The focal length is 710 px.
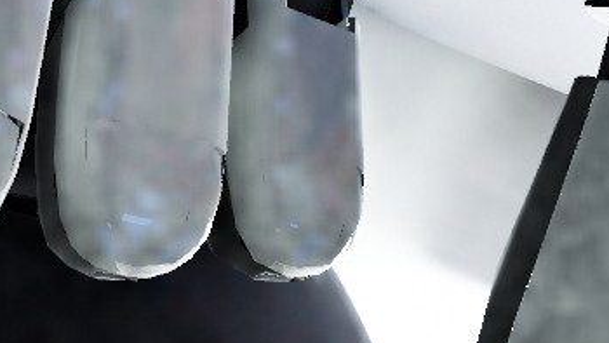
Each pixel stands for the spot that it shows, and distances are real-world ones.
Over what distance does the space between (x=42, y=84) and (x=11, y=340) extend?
2.9cm

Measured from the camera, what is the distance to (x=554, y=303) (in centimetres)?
6.3

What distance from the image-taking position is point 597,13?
91mm

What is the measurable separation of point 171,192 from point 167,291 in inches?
1.56

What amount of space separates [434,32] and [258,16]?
0.328 meters

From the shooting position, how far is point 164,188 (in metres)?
0.064

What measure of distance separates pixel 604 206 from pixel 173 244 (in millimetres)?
38

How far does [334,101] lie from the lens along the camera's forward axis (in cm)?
8.2

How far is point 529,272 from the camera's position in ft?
0.216

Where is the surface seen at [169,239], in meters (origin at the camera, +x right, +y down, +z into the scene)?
(-0.012, 0.006, 0.064)

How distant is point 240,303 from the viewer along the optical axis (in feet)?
0.345

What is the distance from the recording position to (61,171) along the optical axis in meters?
0.064

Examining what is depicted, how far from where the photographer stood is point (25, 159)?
94 mm

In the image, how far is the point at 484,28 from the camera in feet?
1.229

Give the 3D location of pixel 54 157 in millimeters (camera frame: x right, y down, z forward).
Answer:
(-23, -1, 65)

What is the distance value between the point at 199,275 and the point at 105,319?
0.060 ft

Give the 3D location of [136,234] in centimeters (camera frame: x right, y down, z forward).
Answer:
(-1.5, 0.5, 6.2)
